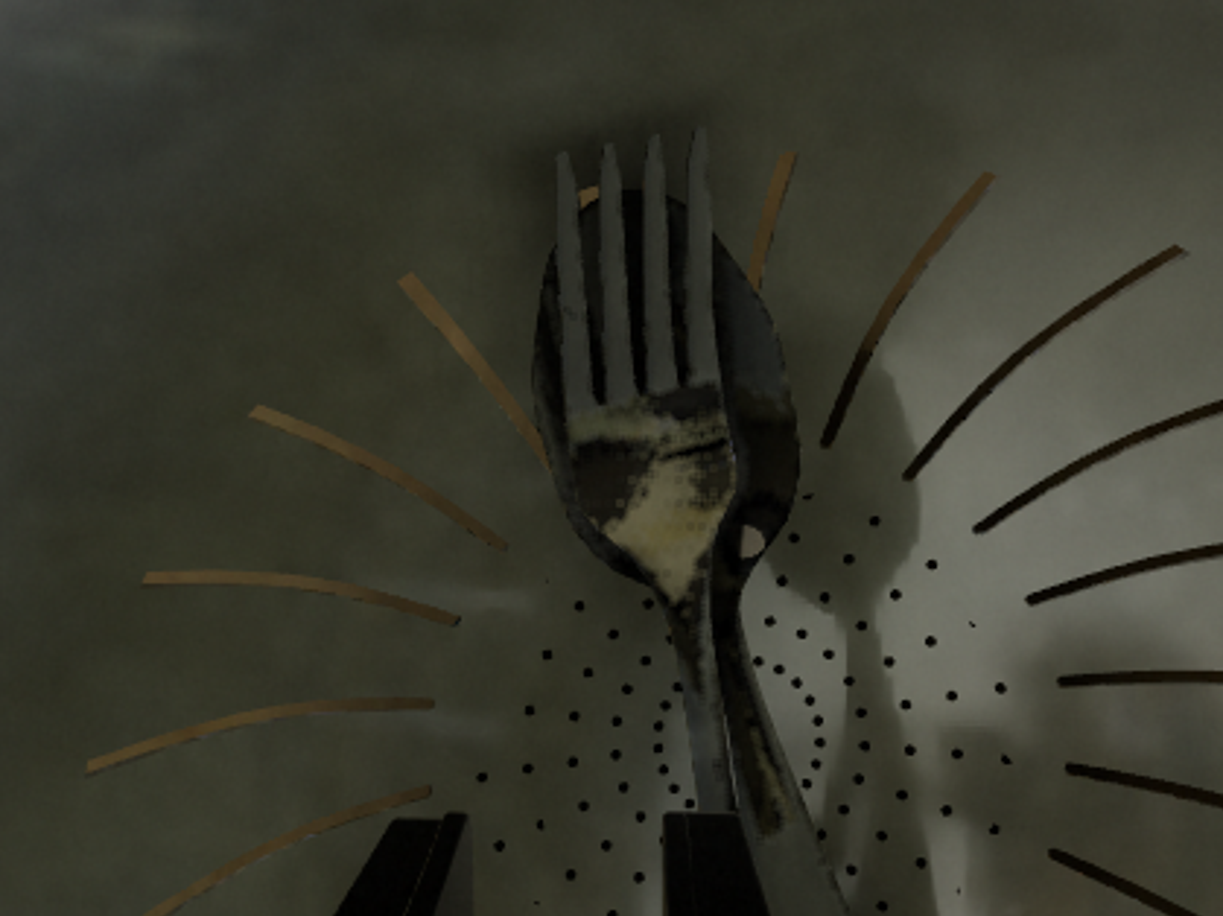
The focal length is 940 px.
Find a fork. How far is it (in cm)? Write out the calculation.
Location: (672, 511)
Opposite edges: (572, 483), (734, 468)
Apparent span = sqrt((734 - 572)**2 + (483 - 468)**2) = 163 px
Physical span ~ 2.7 cm
Depth = focal length * physical span / apparent span = 940 * 2.7 / 163 = 15.6 cm
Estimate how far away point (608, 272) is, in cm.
12.9
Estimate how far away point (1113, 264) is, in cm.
14.2
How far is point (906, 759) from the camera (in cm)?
21.6
